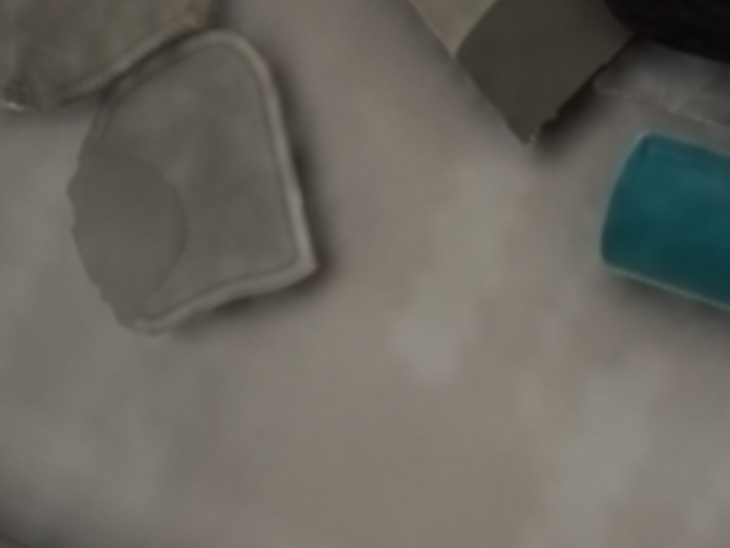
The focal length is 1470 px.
Prompt: distance camera the surface at (9, 477)
Response: 31.2 cm

Prompt: How far is the surface at (9, 477) located from the surface at (228, 303)?
Response: 6.0 cm

Prompt: I'm checking: the surface at (410, 493) further than 70 cm from the camera?
Response: No

Prompt: how far away is the surface at (421, 375) from the camera in this shot
Response: 29.1 cm

Prompt: How far is the surface at (284, 423) to the surface at (367, 541)?
Response: 2.9 cm

Prompt: How far is the surface at (284, 423) from where the picture was taken?
Response: 29.7 cm

Prompt: How far is the surface at (118, 284) from where the picture was taken?
Response: 31.0 cm

Prompt: Find the real distance, not the image one, between the surface at (118, 284) and the surface at (421, 375).
Response: 6.8 cm

